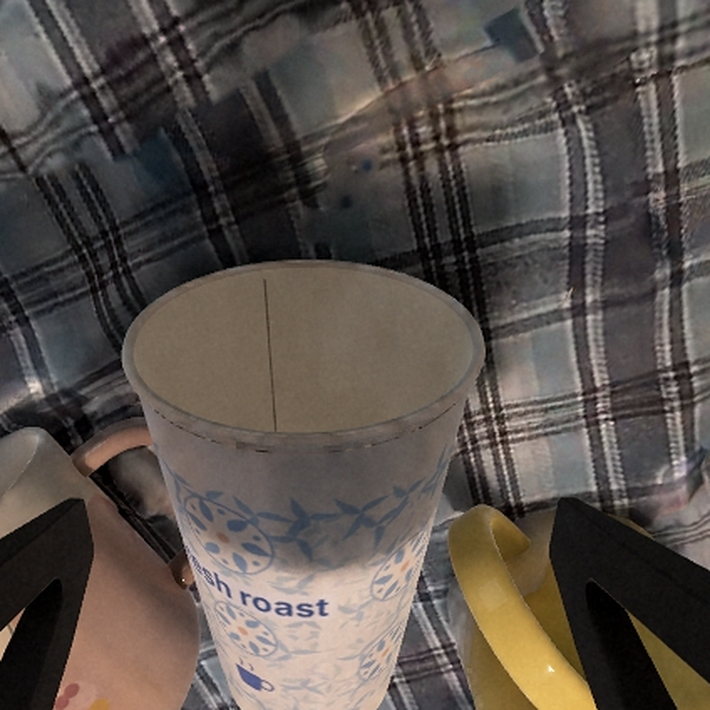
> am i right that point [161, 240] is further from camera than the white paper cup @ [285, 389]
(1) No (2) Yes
1
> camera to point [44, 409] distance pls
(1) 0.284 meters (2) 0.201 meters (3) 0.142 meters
2
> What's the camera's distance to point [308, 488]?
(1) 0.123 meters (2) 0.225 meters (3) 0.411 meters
1
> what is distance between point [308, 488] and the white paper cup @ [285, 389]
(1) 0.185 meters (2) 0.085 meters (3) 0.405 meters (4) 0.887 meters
2
